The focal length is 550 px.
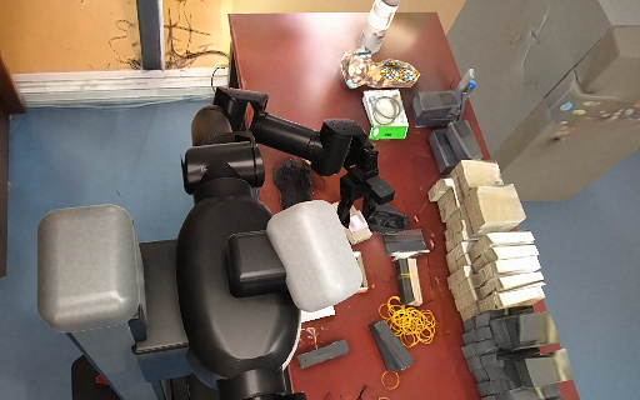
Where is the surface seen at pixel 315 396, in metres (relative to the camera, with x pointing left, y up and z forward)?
(0.011, -0.490, 1.374)

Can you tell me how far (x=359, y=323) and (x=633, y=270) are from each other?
1853 millimetres

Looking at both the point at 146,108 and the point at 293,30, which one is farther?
the point at 146,108

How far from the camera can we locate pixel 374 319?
1495mm

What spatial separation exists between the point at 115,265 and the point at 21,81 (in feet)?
7.035

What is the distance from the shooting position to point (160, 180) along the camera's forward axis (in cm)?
237.6

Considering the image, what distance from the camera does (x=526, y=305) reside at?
56.67 inches

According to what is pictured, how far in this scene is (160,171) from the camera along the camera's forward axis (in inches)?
94.27

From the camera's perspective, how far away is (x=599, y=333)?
2.489 metres

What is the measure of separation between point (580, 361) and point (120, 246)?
7.543 feet

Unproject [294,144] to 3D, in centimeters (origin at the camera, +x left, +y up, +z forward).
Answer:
(6.0, 12.9, 128.4)

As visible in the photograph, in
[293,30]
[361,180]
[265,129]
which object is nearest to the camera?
[265,129]

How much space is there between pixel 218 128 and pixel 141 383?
1.772 ft

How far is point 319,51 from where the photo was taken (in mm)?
1877

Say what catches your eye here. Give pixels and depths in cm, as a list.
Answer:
- dark grey rectangular slab (415, 243): 160.1 cm

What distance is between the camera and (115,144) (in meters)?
2.408

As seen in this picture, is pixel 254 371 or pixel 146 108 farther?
pixel 146 108

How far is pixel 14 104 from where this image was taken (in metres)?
2.316
